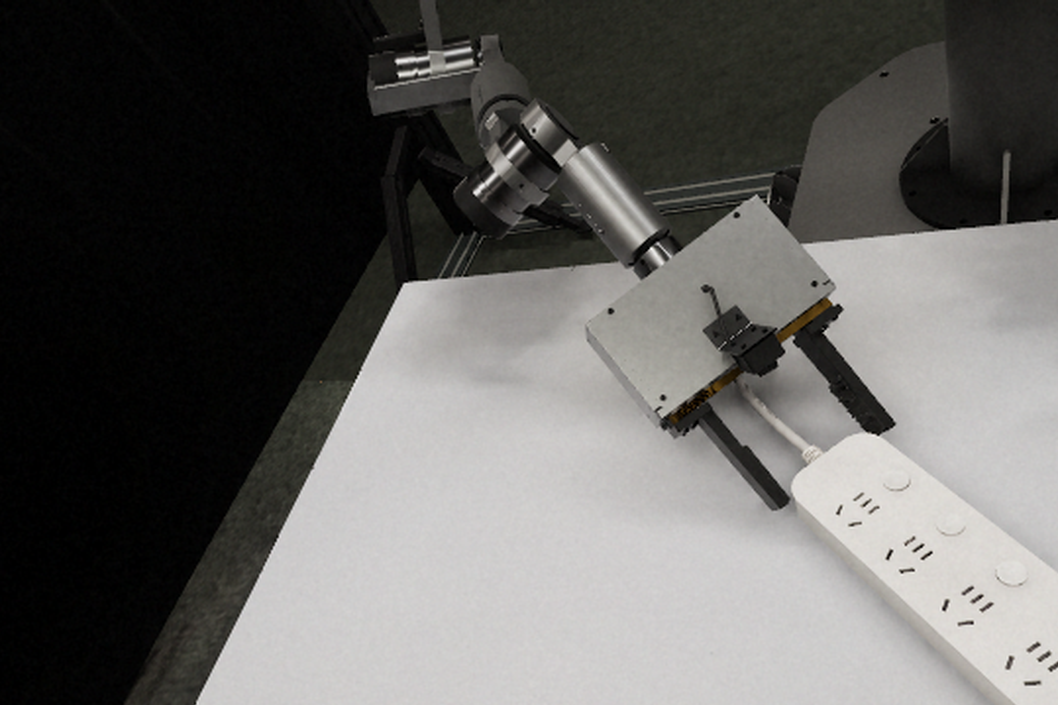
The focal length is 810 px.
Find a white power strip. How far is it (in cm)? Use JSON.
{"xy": [913, 525], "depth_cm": 48.4}
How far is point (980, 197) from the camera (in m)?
1.02
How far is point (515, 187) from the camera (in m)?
0.58
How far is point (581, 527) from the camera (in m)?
0.63
